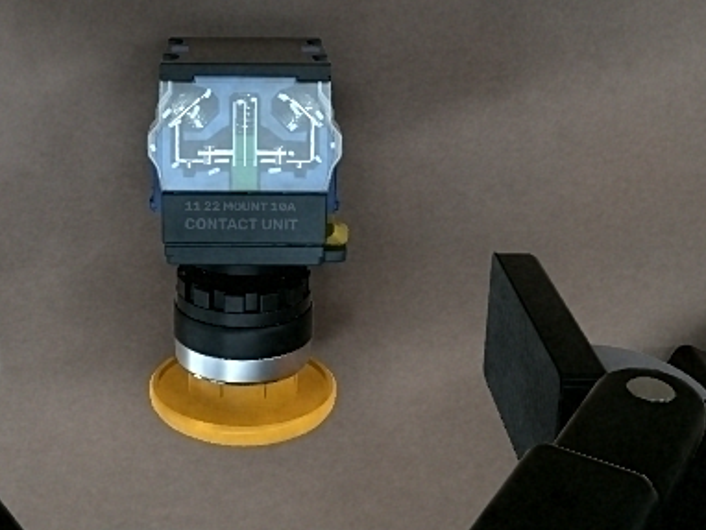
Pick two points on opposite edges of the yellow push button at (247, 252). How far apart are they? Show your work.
True span: about 8.1 cm
Edge pixels: (246, 37), (249, 444)
Apparent span = sqrt((249 - 246)^2 + (444 - 37)^2) = 407 px
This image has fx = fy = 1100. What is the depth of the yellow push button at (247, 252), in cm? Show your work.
Distance = focal length * true span / apparent span = 1100 * 8.1 / 407 = 21.9 cm
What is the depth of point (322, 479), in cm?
26.9
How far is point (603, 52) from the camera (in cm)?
23.6
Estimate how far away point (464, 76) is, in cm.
23.8
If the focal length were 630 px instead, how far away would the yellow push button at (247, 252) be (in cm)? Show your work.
Distance = focal length * true span / apparent span = 630 * 8.1 / 407 = 12.5 cm
